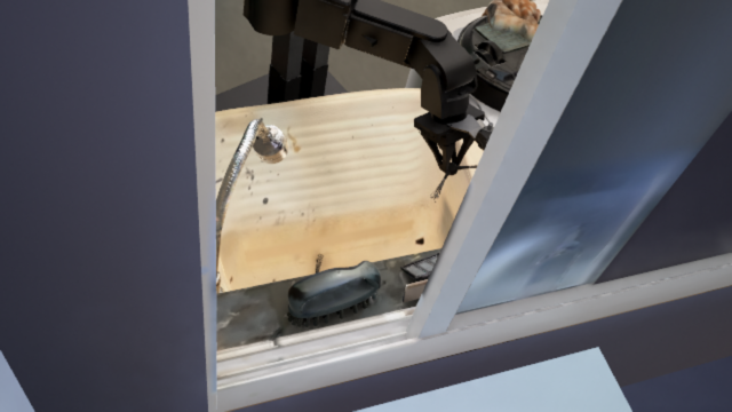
Prompt: please estimate depth for the window sash at (562, 137)
I need it in millimeters.
Response: 696 mm.

Prompt: Distance between the grey scrubbing brush at (359, 278) and the window sash at (562, 137) please
I need it in millimeters.
Response: 410 mm.

Prompt: What is the depth value of the sliding window at (326, 349)? I need it in millimeters.
Response: 964 mm.

Prompt: Now determine: the spot at (463, 161) or the spot at (455, 317), which is farther from the camera?
Response: The spot at (463, 161).

Prompt: Find the distance between the grey scrubbing brush at (359, 278) and the camera. I need it in millimeters.
Response: 1019 mm.

Prompt: How far away does the spot at (470, 280) sit from the point where this was shot? I need it in millimeters.
Response: 850 mm.

